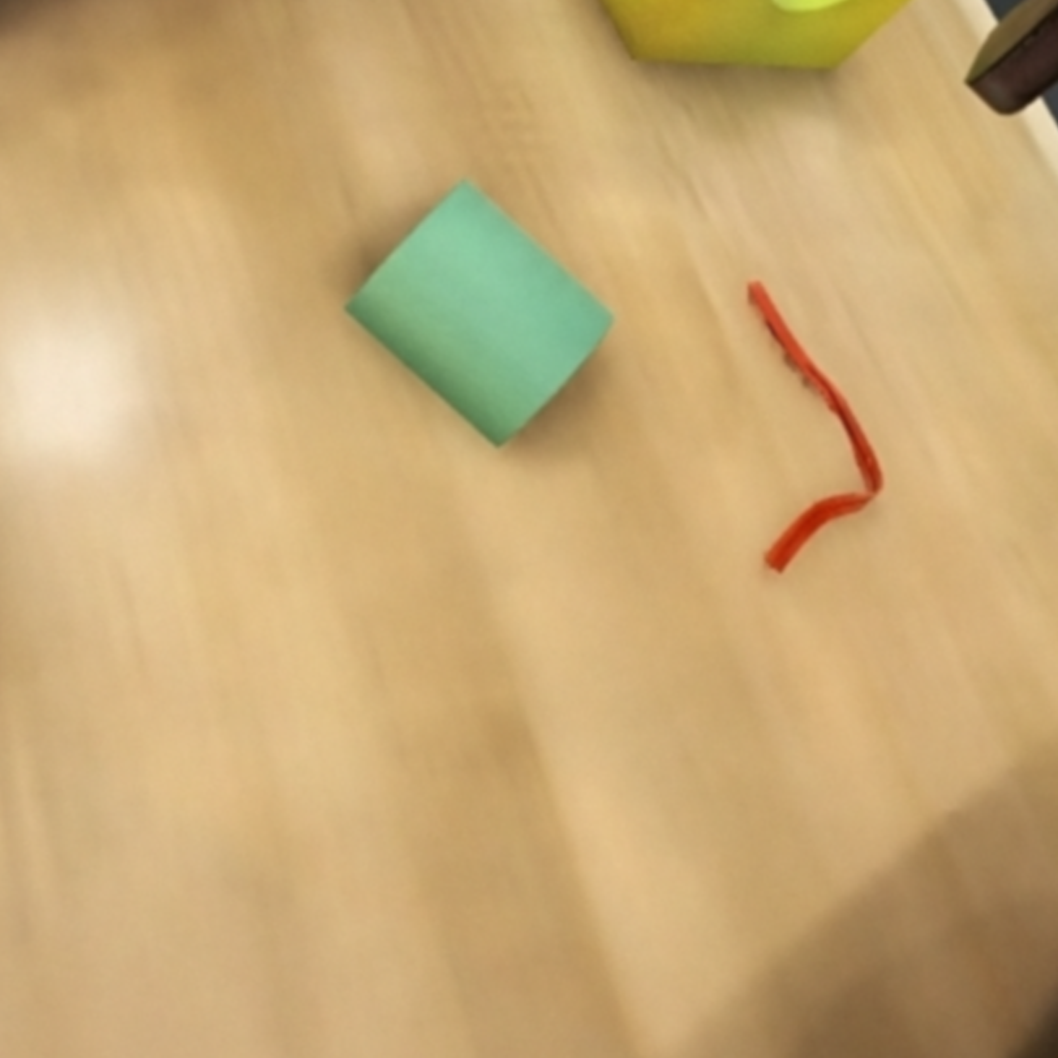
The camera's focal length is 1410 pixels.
the small green half round block at (522,342), width
Reply in plain English. Best guess: 3.6 centimetres.
Which has the larger depth value, the yellow block at (746,1) or the red string? Reply in plain English. Probably the yellow block.
Depth estimate for the small green half round block at (522,342), please. Reply in plain English. Roughly 23.5 centimetres.
